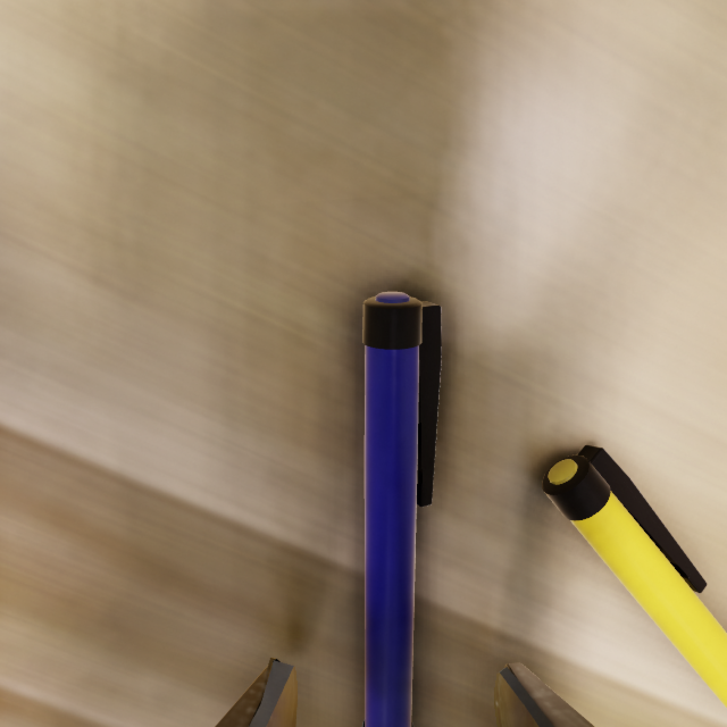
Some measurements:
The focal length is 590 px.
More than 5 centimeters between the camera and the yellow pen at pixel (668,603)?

Yes.

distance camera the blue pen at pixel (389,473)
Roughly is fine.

Approximately 10 centimeters.

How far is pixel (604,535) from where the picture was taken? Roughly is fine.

Pixel (604,535) sits about 11 centimeters away.

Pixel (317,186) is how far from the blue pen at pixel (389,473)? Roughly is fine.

I'd say 5 centimeters.

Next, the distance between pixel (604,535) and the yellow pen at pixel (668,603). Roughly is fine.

2 centimeters or so.

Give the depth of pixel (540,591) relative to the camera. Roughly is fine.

I'd estimate 12 centimeters.

